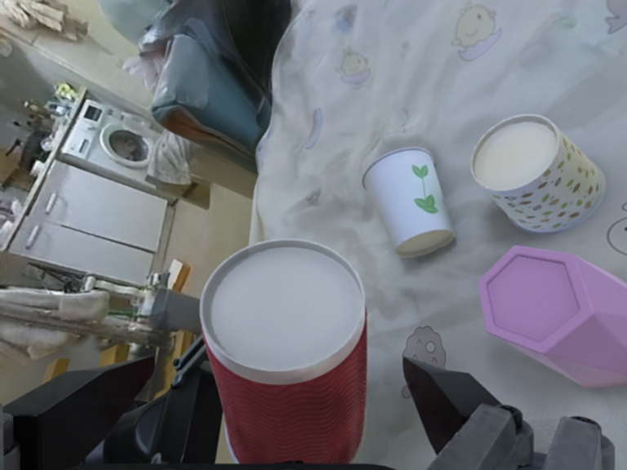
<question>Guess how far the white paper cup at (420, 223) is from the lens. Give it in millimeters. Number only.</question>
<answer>294</answer>
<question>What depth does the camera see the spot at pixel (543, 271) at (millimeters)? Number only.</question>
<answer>169</answer>
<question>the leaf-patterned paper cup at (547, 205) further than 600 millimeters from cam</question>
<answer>Nope</answer>
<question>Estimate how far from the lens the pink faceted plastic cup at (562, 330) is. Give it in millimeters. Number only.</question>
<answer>154</answer>
